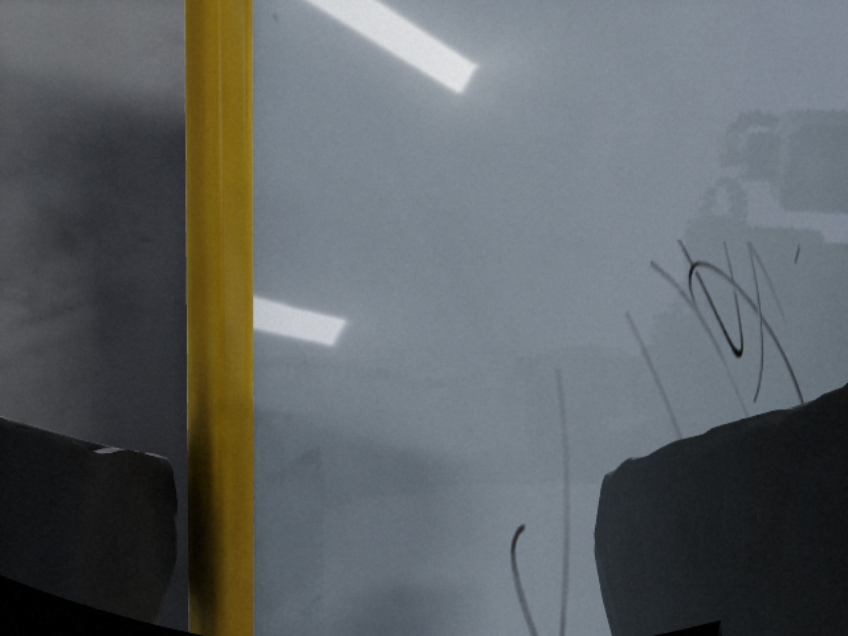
In this wrist-cam shot, is point (732,286) on the left or the right side of the fingers? Answer in a sentence.

I'd say right.

Which way and how far, horizontally and vertically, to line the fingers up with point (583,17)? Round it. Tell me briefly.

3 cm right and 3 cm up, then it's aligned.

Is the gripper currently to the right of point (659,115), so that it must move left? Write 1 for yes and 0 for no.

0

In gripper-forward terms, how far away is point (732,286) from the tips? Round it. Answer in a sentence.

That'd be 10 cm.

Along the tool's pointing axis, how far past the tip is point (659,115)? Round it. Tell me briefly.

Something like 9 cm.

